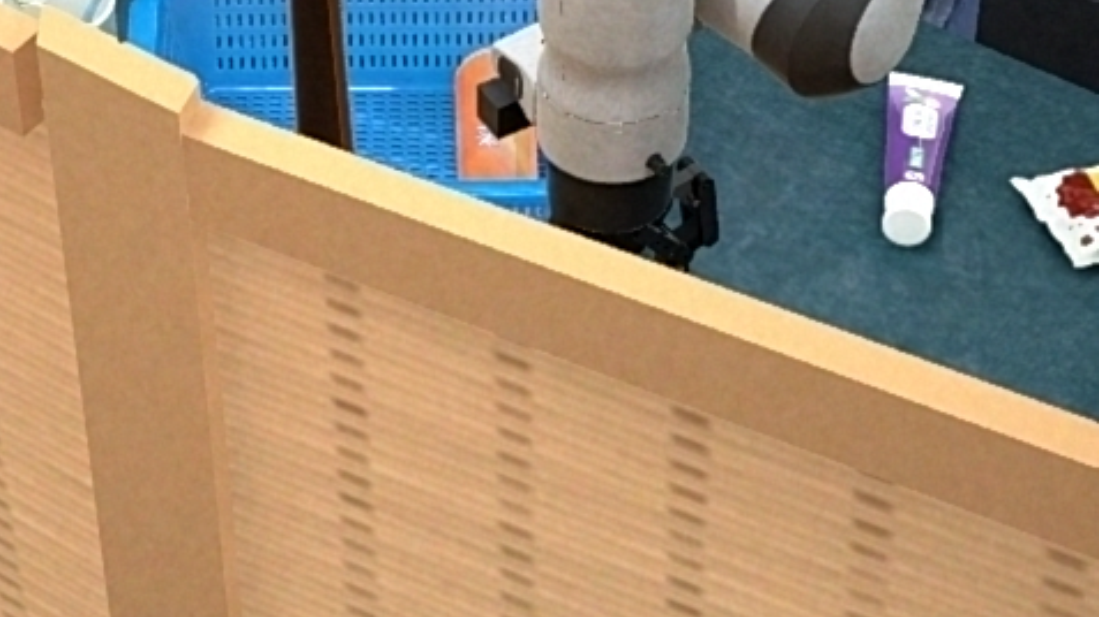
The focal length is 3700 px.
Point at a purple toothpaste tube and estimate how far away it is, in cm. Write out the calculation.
Location: (929, 113)
Opposite edges: (887, 133), (946, 146)
Size in pixels = √((946 - 887)² + (146 - 133)²) = 60 px
Real size ≈ 4.2 cm
Distance = focal length · real size / size in pixels = 3700 · 4.2 / 60 = 259.0 cm
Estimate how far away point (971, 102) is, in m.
2.596
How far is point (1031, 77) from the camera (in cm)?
261.4
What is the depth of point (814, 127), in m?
2.580
